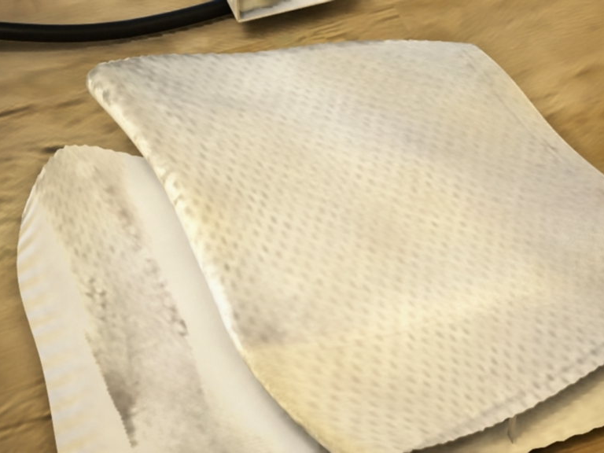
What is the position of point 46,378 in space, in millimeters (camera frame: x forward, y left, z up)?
(547, 74, -44)

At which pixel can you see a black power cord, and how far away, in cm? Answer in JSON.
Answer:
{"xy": [193, 12], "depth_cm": 65.3}

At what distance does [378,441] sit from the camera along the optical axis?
51.2 centimetres

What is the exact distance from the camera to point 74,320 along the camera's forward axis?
1.848ft

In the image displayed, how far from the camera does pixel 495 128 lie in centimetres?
60.2

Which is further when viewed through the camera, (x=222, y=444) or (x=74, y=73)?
(x=74, y=73)

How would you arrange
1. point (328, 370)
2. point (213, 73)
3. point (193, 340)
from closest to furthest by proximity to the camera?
point (328, 370)
point (193, 340)
point (213, 73)

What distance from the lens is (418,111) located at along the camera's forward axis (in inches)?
23.72

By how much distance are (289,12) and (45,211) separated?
0.126 m

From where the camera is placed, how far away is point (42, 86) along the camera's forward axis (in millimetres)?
639

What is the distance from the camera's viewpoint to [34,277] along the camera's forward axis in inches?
22.51

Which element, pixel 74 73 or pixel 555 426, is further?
pixel 74 73

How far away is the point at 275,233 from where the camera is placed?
0.556 meters

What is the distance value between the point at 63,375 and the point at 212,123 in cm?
9.2

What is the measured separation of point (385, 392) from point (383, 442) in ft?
0.057

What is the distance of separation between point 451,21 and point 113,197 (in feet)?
0.464

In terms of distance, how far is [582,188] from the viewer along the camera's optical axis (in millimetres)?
586

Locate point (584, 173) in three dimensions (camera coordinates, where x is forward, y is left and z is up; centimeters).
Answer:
(59.2, -8.9, 1.7)
